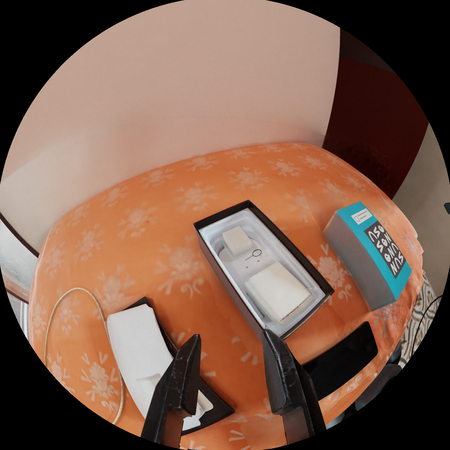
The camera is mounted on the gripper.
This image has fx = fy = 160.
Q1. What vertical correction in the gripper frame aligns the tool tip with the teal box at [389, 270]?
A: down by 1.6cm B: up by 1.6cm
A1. A

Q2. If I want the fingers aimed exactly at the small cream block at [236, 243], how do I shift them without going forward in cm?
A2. Right by 1.2cm / up by 1.3cm.

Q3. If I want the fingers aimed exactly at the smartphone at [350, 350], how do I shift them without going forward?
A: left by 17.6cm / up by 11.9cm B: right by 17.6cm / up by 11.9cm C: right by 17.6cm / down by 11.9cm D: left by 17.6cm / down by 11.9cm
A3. C

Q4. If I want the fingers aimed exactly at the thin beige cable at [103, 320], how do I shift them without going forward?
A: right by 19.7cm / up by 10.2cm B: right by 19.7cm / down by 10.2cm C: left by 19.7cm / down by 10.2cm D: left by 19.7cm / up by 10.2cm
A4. C

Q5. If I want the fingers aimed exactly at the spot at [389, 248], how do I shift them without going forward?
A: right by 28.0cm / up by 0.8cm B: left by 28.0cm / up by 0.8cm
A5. A

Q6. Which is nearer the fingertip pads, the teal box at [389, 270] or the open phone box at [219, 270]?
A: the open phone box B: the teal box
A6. A

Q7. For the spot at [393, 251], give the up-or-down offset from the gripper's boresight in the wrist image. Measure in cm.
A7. Up by 0.3cm.

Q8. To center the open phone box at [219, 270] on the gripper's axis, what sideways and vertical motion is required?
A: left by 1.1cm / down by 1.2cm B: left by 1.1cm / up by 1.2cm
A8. A

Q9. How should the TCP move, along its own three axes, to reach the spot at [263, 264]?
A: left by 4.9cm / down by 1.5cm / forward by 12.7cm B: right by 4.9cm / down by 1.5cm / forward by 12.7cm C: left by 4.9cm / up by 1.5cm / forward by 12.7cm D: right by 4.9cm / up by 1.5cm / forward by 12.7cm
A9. B

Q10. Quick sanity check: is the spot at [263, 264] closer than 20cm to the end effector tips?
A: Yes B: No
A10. A

